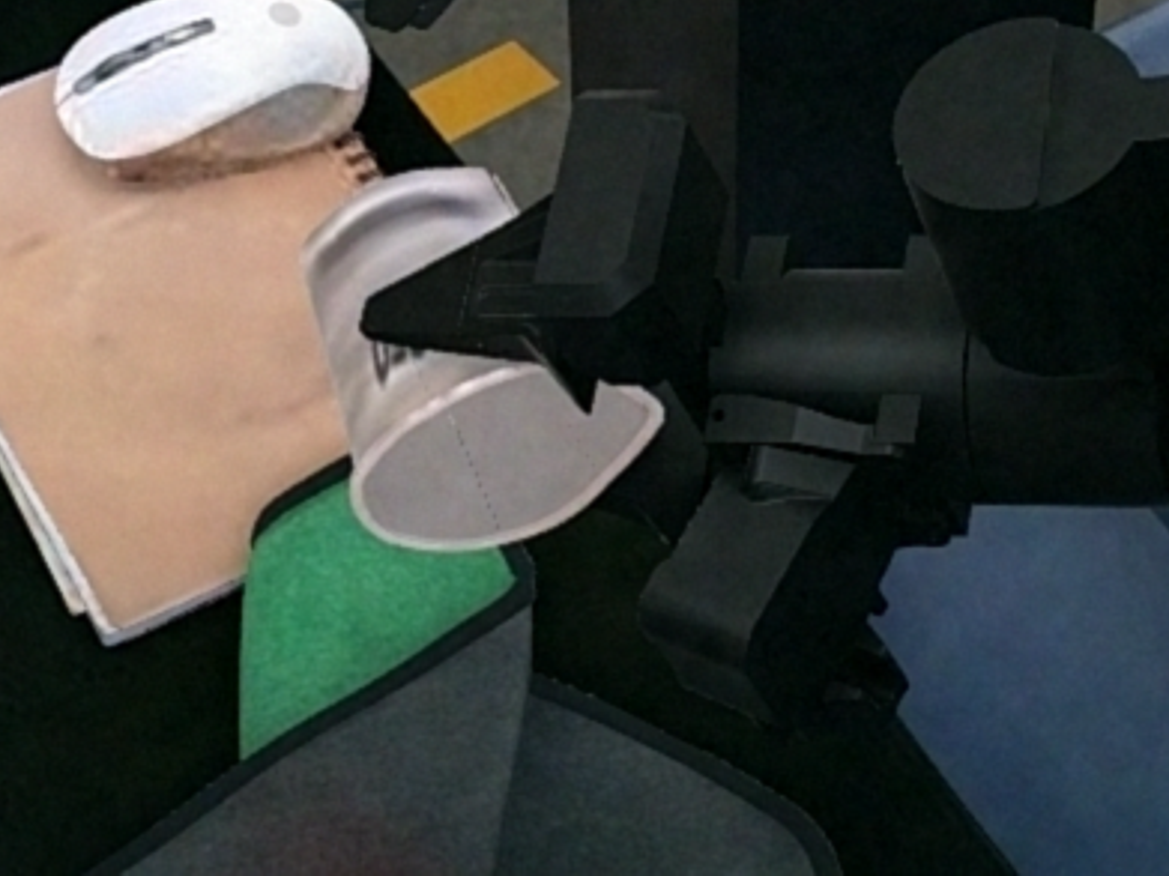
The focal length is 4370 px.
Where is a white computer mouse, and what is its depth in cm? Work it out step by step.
Location: (228, 70)
Edge pixels: (60, 116), (364, 40)
Apparent size = √((364 - 60)² + (116 - 40)²) = 313 px
Real size ≈ 9.9 cm
Depth = focal length × real size / apparent size = 4370 × 9.9 / 313 = 138.2 cm
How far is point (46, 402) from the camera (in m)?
1.32
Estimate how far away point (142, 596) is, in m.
1.27
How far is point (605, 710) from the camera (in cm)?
124.2
